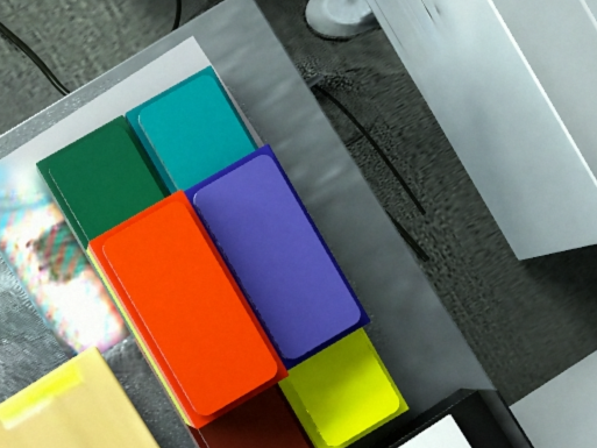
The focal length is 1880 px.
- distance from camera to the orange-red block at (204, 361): 1.62 m.
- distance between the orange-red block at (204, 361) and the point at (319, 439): 0.21 m.
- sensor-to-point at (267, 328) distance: 1.70 m.
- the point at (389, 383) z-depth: 1.77 m.
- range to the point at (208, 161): 1.76 m.
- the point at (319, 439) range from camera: 1.78 m.
